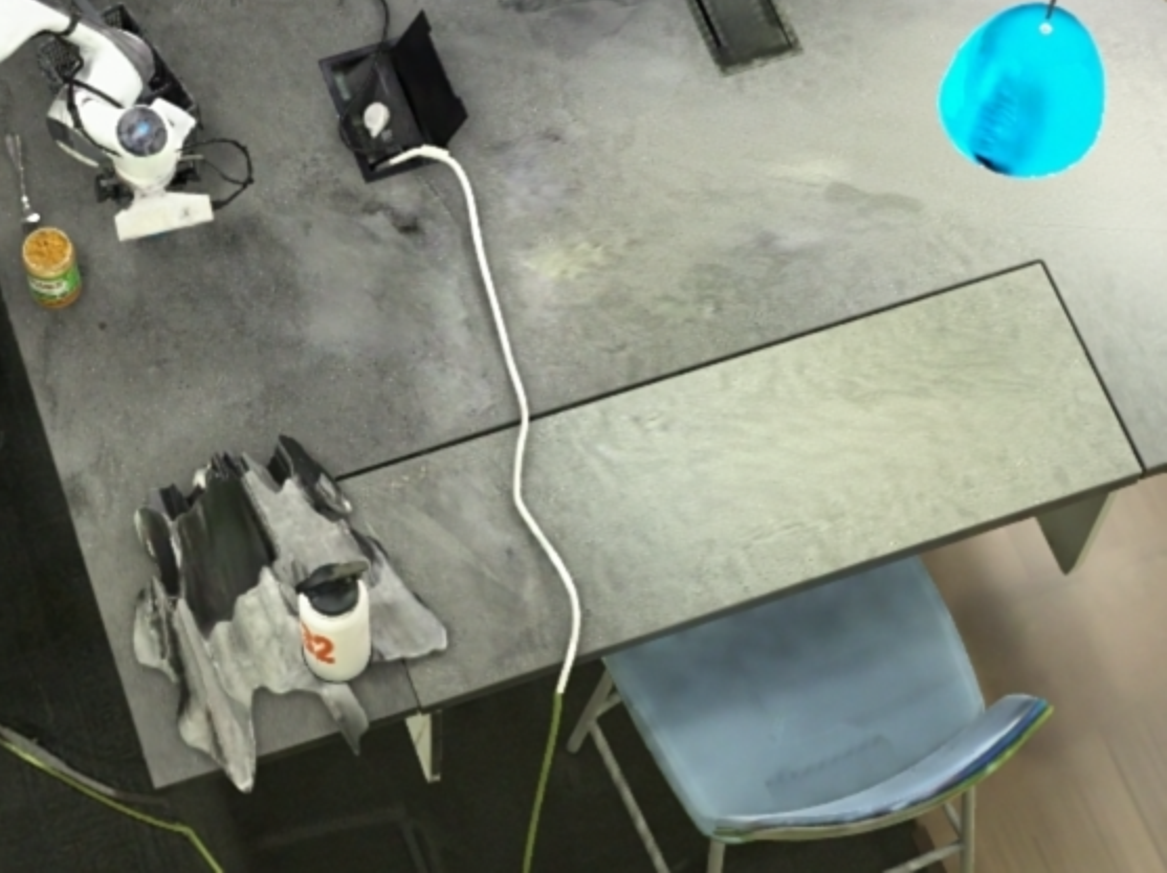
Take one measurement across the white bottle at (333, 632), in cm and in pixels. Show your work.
Physical size ≈ 9.0 cm
Opposite edges: (301, 636), (368, 629)
Size in the image = √((368 − 301)² + (636 − 629)²) = 67 px
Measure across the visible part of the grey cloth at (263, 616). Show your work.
Physical size ≈ 45.2 cm
Opposite edges: (169, 488), (360, 747)
Size in the image = √((360 − 169)² + (747 − 488)²) = 322 px
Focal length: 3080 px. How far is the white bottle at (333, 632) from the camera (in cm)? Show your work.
Distance = focal length × physical size ÷ size in the image = 3080 × 9.0 ÷ 67 = 413.7 cm
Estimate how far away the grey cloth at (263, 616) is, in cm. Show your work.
Distance = focal length × physical size ÷ size in the image = 3080 × 45.2 ÷ 322 = 432.3 cm
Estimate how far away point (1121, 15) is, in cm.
467.3
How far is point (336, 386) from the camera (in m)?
4.406
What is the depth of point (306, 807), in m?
5.110
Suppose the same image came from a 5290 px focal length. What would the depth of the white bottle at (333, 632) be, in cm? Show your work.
Distance = focal length × physical size ÷ size in the image = 5290 × 9.0 ÷ 67 = 710.6 cm
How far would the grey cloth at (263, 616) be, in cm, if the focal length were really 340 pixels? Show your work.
Distance = focal length × physical size ÷ size in the image = 340 × 45.2 ÷ 322 = 47.7 cm
